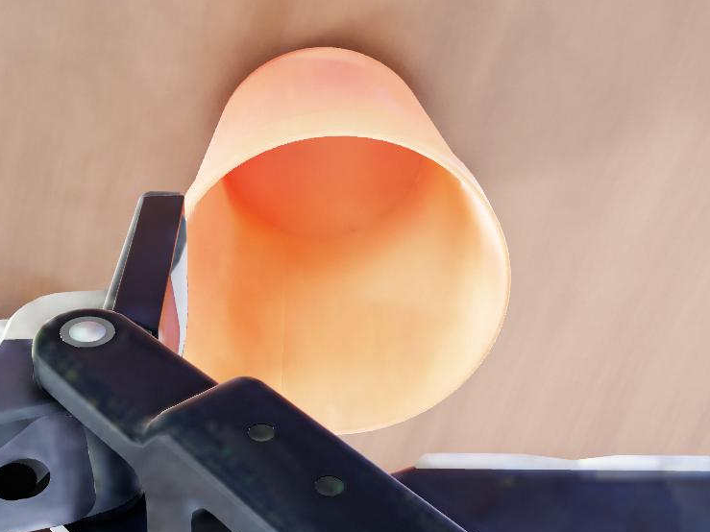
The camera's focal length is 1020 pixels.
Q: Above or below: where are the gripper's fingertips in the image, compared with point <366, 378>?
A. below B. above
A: B
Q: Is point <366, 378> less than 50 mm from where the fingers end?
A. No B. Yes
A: A
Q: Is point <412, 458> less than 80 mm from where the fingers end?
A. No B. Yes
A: A
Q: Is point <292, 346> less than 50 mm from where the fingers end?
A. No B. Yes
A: A
